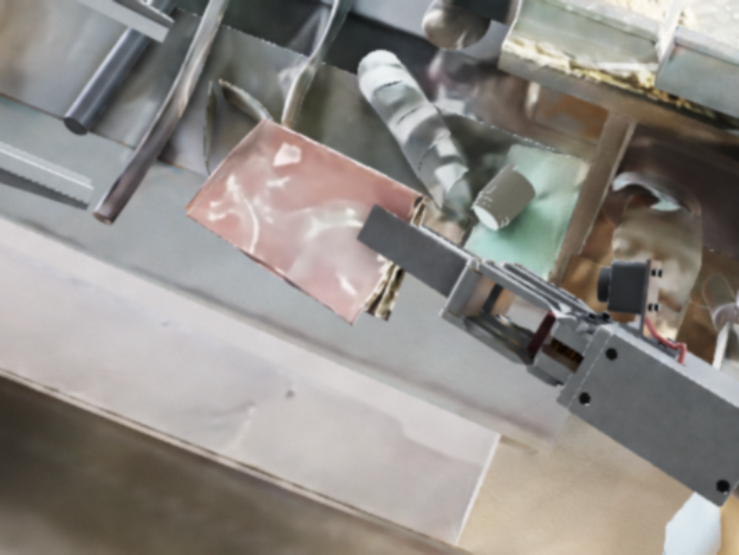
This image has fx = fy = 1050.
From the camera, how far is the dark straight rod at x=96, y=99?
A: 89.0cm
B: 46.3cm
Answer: A: 89.0cm
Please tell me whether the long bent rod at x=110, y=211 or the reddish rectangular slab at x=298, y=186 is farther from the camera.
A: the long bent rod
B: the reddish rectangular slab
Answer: A: the long bent rod
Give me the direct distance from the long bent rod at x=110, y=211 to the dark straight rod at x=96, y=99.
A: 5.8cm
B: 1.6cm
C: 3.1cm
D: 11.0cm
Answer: D: 11.0cm
